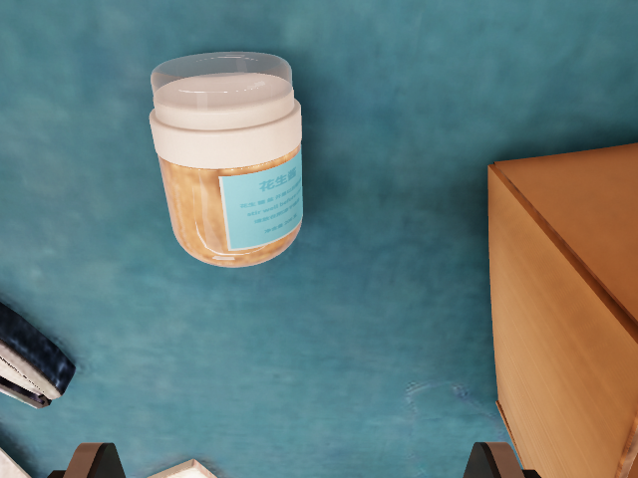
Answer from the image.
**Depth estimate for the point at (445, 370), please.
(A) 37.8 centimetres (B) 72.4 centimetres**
(A)

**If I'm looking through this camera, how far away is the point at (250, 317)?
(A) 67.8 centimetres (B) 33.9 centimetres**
(B)

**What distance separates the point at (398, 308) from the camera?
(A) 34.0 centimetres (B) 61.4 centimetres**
(A)

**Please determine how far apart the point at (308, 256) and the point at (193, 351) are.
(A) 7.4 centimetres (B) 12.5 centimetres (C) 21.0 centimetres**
(B)

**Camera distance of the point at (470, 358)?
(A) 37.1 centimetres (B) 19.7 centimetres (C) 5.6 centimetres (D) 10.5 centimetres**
(A)

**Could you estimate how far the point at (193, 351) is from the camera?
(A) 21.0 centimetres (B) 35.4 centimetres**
(B)

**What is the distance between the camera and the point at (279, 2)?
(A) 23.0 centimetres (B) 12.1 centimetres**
(A)

